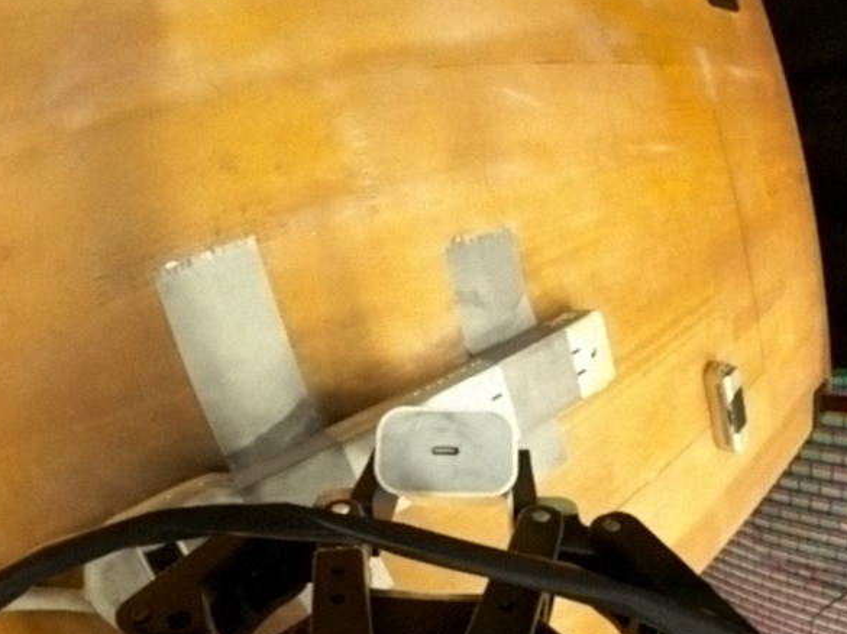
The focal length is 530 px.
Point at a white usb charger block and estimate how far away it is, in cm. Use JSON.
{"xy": [406, 463], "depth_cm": 14.7}
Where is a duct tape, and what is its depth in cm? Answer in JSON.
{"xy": [251, 353], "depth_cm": 20.8}
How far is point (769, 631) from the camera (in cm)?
102.5
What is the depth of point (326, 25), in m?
0.225
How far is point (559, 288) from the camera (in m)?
0.312
